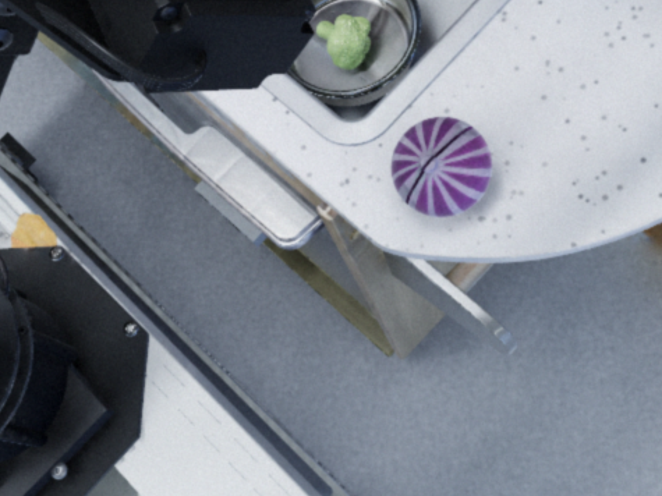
Compare the green broccoli near column 347, row 46 with the purple striped vegetable near column 442, row 149: which one is closer to the camera? Answer in JSON.

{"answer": "purple striped vegetable"}

Compare the spot at pixel column 370, row 121 with the spot at pixel column 344, row 482: which one is closer to the camera? Answer in JSON.

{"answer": "spot at pixel column 370, row 121"}

Compare the spot at pixel column 385, row 495 with the spot at pixel column 85, row 262: which one is closer to the camera? Answer in JSON.

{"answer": "spot at pixel column 85, row 262"}

Compare the spot at pixel column 622, row 315 with the spot at pixel column 10, row 84: which one is closer to the camera? Answer in JSON.

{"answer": "spot at pixel column 622, row 315"}

